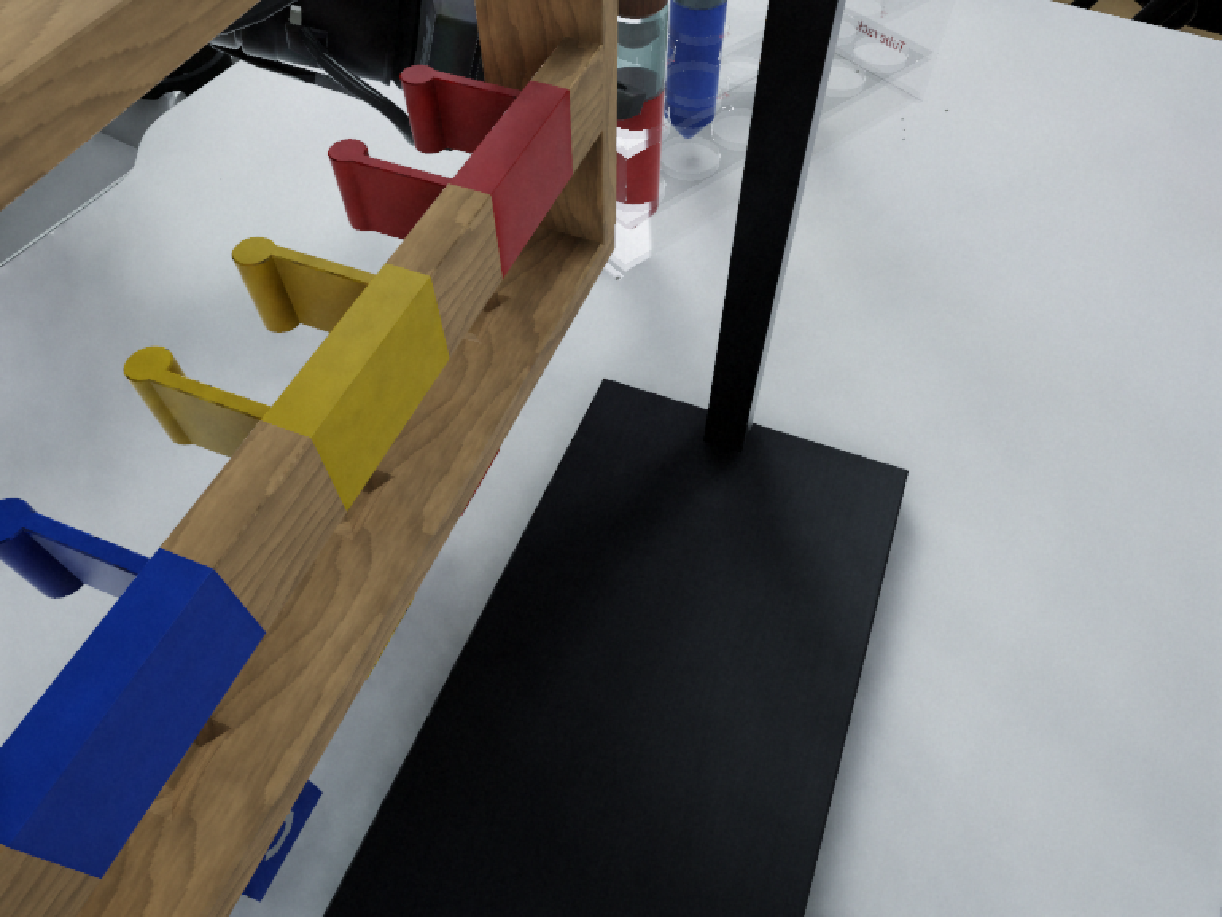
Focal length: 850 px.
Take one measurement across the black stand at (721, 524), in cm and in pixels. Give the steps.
Real size: about 13.1 cm
Opposite edges: (566, 449), (878, 601)
Size in pixels = sqrt((878 - 566)^2 + (601 - 449)^2) = 347 px
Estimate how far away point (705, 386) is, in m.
0.380
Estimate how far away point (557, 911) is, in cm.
24.6
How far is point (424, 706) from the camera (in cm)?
29.7
